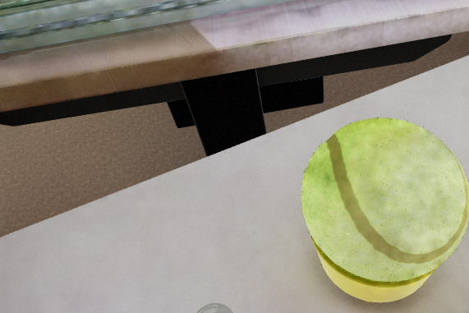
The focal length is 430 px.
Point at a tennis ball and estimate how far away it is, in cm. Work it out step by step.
Pixel: (417, 192)
Edges: (312, 154), (458, 245)
Apparent size = √((458 − 312)² + (245 − 154)²) = 172 px
True size ≈ 6.0 cm
Depth = focal length × true size / apparent size = 430 × 6.0 / 172 = 15.0 cm
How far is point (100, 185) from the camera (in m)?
1.413
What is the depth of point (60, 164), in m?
1.495
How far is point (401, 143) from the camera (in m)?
0.150
